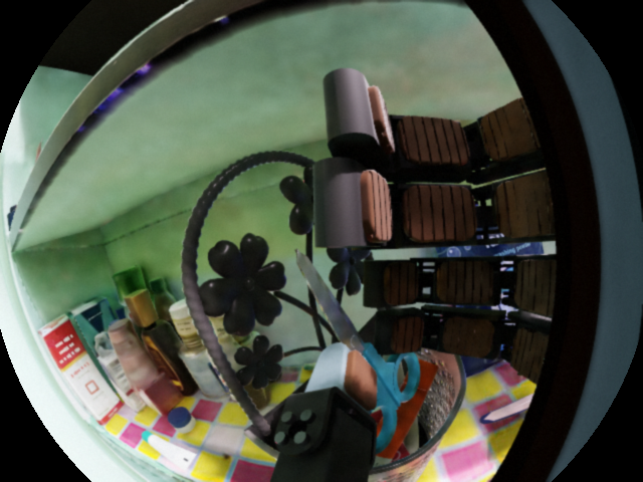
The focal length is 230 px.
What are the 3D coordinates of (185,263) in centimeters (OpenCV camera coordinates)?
(-5.1, 0.8, 7.6)

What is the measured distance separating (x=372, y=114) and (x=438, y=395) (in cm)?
18.6

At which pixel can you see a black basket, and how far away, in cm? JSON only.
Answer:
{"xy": [246, 267], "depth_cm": 9.5}

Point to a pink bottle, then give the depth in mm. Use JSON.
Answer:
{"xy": [140, 376], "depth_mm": 193}

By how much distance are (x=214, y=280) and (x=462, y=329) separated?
0.11 metres

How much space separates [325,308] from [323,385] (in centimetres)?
3.1

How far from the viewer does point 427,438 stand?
13.8 cm

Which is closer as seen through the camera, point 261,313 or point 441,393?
point 261,313

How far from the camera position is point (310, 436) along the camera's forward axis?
42 millimetres

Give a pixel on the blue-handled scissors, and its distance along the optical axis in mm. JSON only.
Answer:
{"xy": [341, 319], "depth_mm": 92}

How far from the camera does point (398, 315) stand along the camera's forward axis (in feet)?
0.31

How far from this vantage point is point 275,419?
0.307ft

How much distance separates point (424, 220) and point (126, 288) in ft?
1.24

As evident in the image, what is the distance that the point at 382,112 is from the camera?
4.7 cm

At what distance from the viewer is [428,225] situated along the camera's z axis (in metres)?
0.06

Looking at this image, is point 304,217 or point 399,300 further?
point 304,217

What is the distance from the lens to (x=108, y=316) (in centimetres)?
24.0

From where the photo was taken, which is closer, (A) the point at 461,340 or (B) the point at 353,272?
(A) the point at 461,340

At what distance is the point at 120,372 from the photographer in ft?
0.64

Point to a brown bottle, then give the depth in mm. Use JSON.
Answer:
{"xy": [155, 337], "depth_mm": 225}

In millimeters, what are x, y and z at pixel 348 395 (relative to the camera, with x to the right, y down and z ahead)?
(8, 48, 60)
